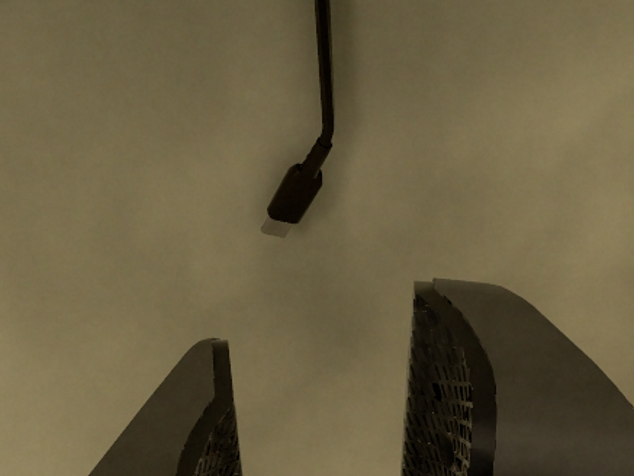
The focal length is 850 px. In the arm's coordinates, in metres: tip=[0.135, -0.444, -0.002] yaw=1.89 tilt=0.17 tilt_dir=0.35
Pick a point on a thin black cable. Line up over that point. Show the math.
Thin black cable: at (282, 211)
Going straight down, the gripper lands at: (308, 52)
Error right in the picture ≈ -0.008 m
Error up in the picture ≈ -0.040 m
Picture right, in the arm's axes = (cos(yaw), sin(yaw)) = (cos(1.89), sin(1.89)) = (-0.314, 0.949)
Picture up, in the arm's axes = (-sin(yaw), cos(yaw)) = (-0.949, -0.314)
Move = error right × picture right + error up × picture up = -0.008 × (-0.314, 0.949) + (-0.040) × (-0.949, -0.314) = (0.040, 0.005) m
Target = tip + move = (0.135, -0.444) + (0.040, 0.005) = (0.175, -0.439) m
Distance to move = √(0.040² + 0.005²) = 0.040 m
Lined up already (within 0.02 m)? 0.040 ≥ 0.02, so no
